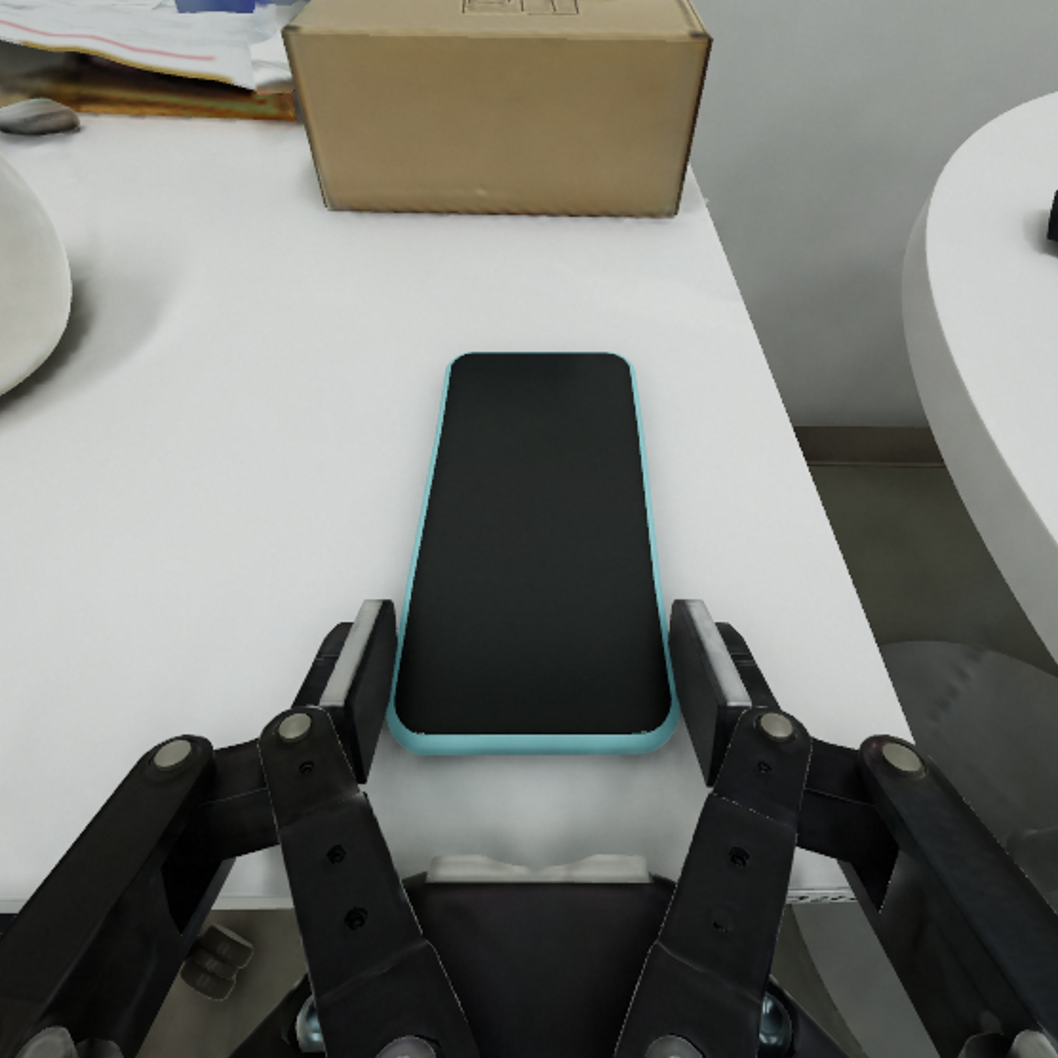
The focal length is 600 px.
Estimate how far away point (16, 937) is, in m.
0.075
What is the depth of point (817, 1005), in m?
0.672
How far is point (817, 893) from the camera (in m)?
0.131
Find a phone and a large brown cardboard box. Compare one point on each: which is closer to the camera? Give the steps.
Phone: at (491, 640), depth ≈ 15.2 cm
Large brown cardboard box: at (626, 56), depth ≈ 25.8 cm
Compare the depths: 15.2 < 25.8
Closer to the camera: phone
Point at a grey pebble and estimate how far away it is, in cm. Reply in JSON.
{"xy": [31, 117], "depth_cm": 36.7}
